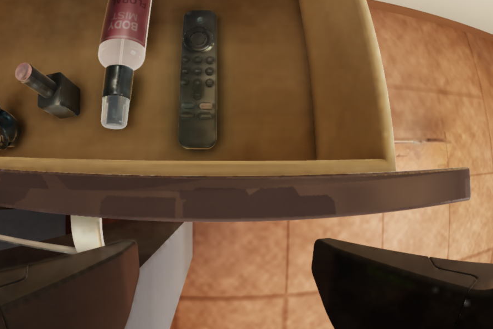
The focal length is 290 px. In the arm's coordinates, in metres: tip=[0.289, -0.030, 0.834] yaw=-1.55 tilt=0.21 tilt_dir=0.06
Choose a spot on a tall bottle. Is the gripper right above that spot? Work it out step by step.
Tall bottle: pixel (128, 22)
Going straight down, the gripper lands at: (213, 198)
Error right in the picture: about -0.081 m
Error up in the picture: about 0.171 m
Picture right, in the arm's axes = (cos(yaw), sin(yaw)) = (cos(-1.55), sin(-1.55)) = (0.021, -1.000)
Picture up, in the arm's axes = (-sin(yaw), cos(yaw)) = (1.000, 0.021)
Move = error right * picture right + error up * picture up = -0.081 * (0.021, -1.000) + 0.171 * (1.000, 0.021) = (0.169, 0.085) m
New position = tip + move = (0.289, -0.030) + (0.169, 0.085) = (0.458, 0.055) m
Length of the move = sqrt(0.169^2 + 0.085^2) = 0.189 m
Lined up (within 0.02 m)? 0.189 >= 0.02, so no
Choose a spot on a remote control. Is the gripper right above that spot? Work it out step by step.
Remote control: pixel (192, 72)
Going straight down, the gripper lands at: (213, 198)
Error right in the picture: about -0.022 m
Error up in the picture: about 0.129 m
Picture right, in the arm's axes = (cos(yaw), sin(yaw)) = (cos(-1.55), sin(-1.55)) = (0.021, -1.000)
Picture up, in the arm's axes = (-sin(yaw), cos(yaw)) = (1.000, 0.021)
Move = error right * picture right + error up * picture up = -0.022 * (0.021, -1.000) + 0.129 * (1.000, 0.021) = (0.129, 0.025) m
New position = tip + move = (0.289, -0.030) + (0.129, 0.025) = (0.418, -0.005) m
Length of the move = sqrt(0.129^2 + 0.025^2) = 0.131 m
Lined up (within 0.02 m)? 0.131 >= 0.02, so no
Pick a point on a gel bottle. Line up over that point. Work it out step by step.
Gel bottle: pixel (55, 106)
Going straight down, the gripper lands at: (213, 198)
Error right in the picture: about -0.147 m
Error up in the picture: about 0.093 m
Picture right, in the arm's axes = (cos(yaw), sin(yaw)) = (cos(-1.55), sin(-1.55)) = (0.021, -1.000)
Picture up, in the arm's axes = (-sin(yaw), cos(yaw)) = (1.000, 0.021)
Move = error right * picture right + error up * picture up = -0.147 * (0.021, -1.000) + 0.093 * (1.000, 0.021) = (0.090, 0.149) m
New position = tip + move = (0.289, -0.030) + (0.090, 0.149) = (0.379, 0.119) m
Length of the move = sqrt(0.090^2 + 0.149^2) = 0.174 m
Lined up already (within 0.02 m)? 0.174 >= 0.02, so no
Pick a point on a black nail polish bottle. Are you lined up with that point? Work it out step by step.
Black nail polish bottle: pixel (5, 124)
Going straight down, the gripper lands at: (213, 198)
Error right in the picture: about -0.214 m
Error up in the picture: about 0.078 m
Picture right, in the arm's axes = (cos(yaw), sin(yaw)) = (cos(-1.55), sin(-1.55)) = (0.021, -1.000)
Picture up, in the arm's axes = (-sin(yaw), cos(yaw)) = (1.000, 0.021)
Move = error right * picture right + error up * picture up = -0.214 * (0.021, -1.000) + 0.078 * (1.000, 0.021) = (0.074, 0.216) m
New position = tip + move = (0.289, -0.030) + (0.074, 0.216) = (0.363, 0.186) m
Length of the move = sqrt(0.074^2 + 0.216^2) = 0.228 m
Lined up (within 0.02 m)? 0.228 >= 0.02, so no
